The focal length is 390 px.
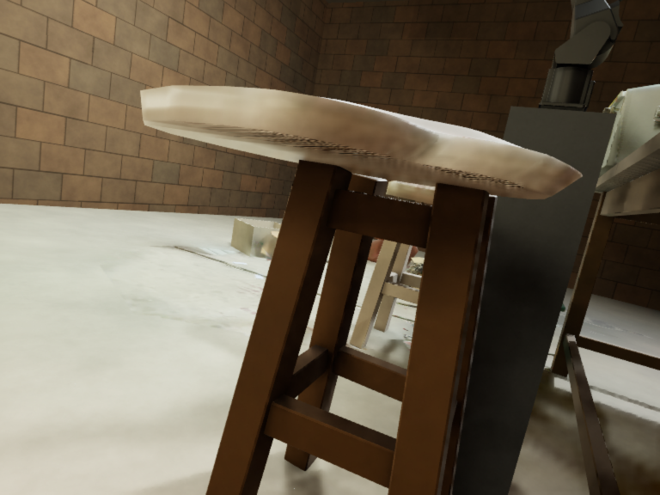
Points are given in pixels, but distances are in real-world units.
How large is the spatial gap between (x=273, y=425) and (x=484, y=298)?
1.304 ft

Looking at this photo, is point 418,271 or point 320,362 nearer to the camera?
point 320,362

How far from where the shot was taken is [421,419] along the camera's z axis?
380 mm

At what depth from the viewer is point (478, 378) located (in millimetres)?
662

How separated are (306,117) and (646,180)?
2.985ft

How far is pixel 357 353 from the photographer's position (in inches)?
24.63

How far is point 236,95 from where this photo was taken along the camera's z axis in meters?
0.190

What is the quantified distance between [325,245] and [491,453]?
50.0 cm

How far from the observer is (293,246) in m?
0.420

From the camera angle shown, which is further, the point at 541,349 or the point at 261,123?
the point at 541,349

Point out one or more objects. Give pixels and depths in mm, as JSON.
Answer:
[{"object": "wooden stool", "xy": [487, 168], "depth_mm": 216}]

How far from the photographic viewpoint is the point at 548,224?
60.1 centimetres

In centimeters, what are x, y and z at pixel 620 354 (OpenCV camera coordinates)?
(99.8, 36.7, 134.5)

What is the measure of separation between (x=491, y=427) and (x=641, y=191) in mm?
593

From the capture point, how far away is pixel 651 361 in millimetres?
1309

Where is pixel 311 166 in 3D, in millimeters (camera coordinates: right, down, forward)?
(-19, -85, 412)

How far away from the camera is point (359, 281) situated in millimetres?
614

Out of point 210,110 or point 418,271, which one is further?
point 418,271
